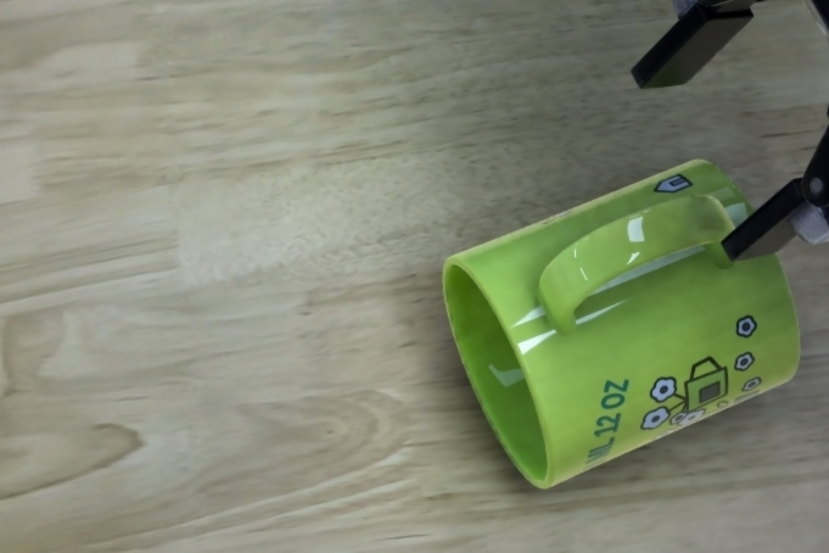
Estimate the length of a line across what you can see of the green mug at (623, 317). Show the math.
Physical size ≈ 8.2 cm
Edge pixels: (576, 207), (672, 432)
Size in pixels = √((672 - 576)² + (432 - 207)²) = 245 px
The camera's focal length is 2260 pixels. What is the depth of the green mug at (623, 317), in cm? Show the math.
Distance from the camera = focal length · physical size / size in pixels = 2260 · 8.2 / 245 = 75.6 cm
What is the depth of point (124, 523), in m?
0.790
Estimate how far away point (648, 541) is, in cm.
78.2
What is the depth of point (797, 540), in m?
0.781
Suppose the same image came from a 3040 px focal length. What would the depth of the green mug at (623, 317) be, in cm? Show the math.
Distance from the camera = focal length · physical size / size in pixels = 3040 · 8.2 / 245 = 101.7 cm
